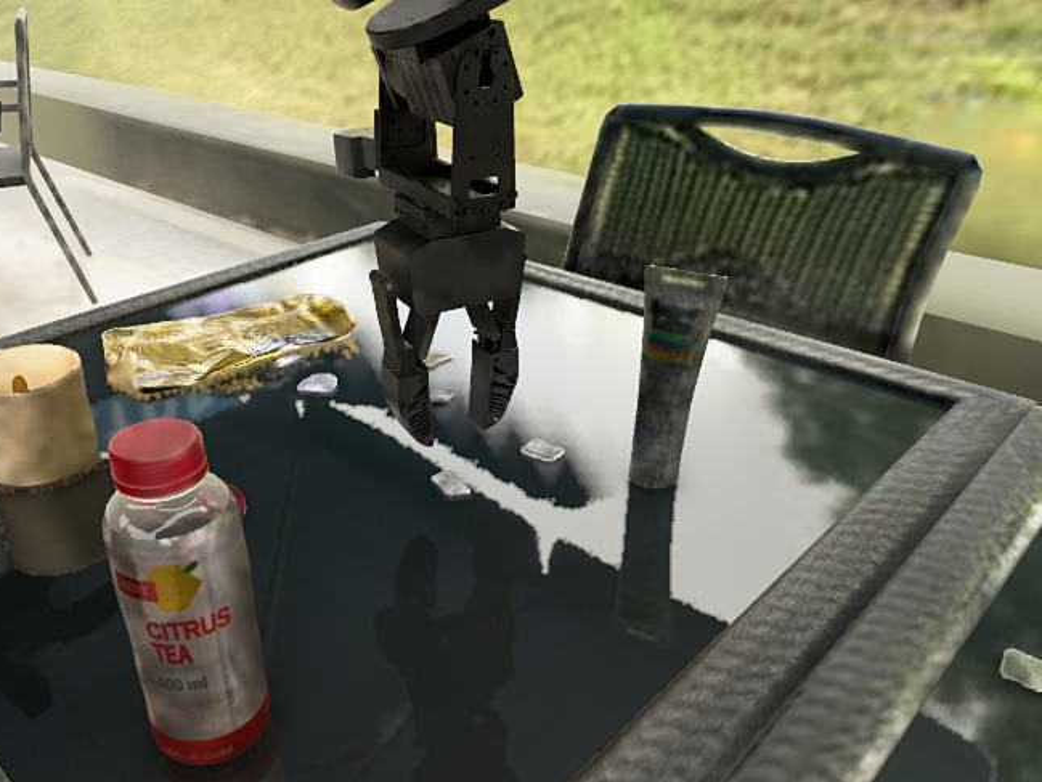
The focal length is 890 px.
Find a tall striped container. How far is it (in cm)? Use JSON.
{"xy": [663, 423], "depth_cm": 61.8}
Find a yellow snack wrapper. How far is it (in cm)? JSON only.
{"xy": [170, 342], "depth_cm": 84.3}
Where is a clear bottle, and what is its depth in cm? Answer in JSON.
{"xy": [214, 707], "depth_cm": 42.4}
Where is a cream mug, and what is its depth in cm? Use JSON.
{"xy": [8, 434], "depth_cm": 64.3}
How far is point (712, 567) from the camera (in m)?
0.571
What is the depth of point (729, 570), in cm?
56.8
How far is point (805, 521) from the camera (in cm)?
61.1
